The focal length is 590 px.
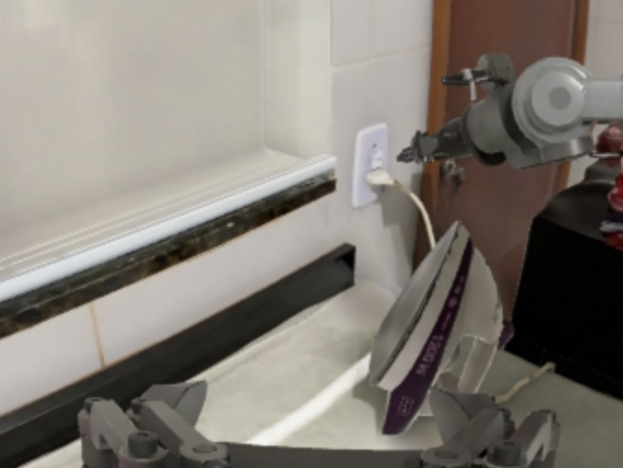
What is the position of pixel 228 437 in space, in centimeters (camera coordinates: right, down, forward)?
(-8.8, 22.9, 63.0)

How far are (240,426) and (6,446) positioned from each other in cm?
25.9

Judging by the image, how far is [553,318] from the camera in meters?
0.784

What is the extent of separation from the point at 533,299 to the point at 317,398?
1.106 feet

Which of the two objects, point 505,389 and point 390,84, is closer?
point 505,389

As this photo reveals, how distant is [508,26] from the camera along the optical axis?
113.8 cm

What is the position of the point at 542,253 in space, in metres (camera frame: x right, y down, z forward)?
(0.313, 0.032, 0.760)

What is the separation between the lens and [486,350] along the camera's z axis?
0.599 meters

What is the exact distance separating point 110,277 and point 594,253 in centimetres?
58.6

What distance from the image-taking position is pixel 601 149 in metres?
0.699

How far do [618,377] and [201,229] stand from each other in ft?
1.964

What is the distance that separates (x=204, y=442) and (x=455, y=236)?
1.513 feet

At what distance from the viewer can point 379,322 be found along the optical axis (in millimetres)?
835

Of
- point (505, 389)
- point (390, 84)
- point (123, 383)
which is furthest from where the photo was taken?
point (390, 84)

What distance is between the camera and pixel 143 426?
0.486 ft

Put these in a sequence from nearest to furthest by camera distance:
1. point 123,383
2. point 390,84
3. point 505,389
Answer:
point 123,383 → point 505,389 → point 390,84

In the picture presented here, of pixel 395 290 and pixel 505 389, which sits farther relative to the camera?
pixel 395 290

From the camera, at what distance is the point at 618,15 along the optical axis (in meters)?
1.434

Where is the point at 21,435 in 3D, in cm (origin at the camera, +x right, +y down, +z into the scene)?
(-29.2, 21.6, 53.3)

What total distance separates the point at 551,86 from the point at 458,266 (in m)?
0.195

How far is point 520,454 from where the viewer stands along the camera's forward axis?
11.4cm

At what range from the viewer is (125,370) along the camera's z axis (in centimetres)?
61.5
